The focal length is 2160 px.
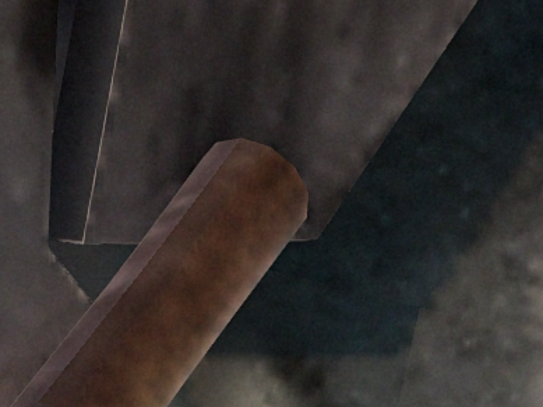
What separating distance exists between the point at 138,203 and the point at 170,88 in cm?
2.7

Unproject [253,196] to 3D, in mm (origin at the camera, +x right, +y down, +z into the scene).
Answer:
(-4, -2, 470)

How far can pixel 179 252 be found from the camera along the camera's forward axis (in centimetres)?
45.2

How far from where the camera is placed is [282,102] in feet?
1.663

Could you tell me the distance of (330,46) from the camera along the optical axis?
20.11 inches

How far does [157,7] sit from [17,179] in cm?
5.1

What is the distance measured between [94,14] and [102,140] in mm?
40

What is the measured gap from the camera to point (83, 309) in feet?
1.618

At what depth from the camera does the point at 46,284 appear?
490mm

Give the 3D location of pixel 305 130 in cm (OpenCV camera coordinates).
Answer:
(0.8, -1.7, 50.9)

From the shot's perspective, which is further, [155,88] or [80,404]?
[155,88]

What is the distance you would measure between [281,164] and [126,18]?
0.166 feet

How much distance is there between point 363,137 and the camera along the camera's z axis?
514 millimetres

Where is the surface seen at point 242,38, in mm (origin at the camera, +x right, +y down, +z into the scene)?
(-7, -38, 503)

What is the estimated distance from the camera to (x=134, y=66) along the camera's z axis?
494 millimetres

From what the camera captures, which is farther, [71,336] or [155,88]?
[155,88]

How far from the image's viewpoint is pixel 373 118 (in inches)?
20.27

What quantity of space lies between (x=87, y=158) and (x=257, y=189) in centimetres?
4.9

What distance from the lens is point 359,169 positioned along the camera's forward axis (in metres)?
0.514
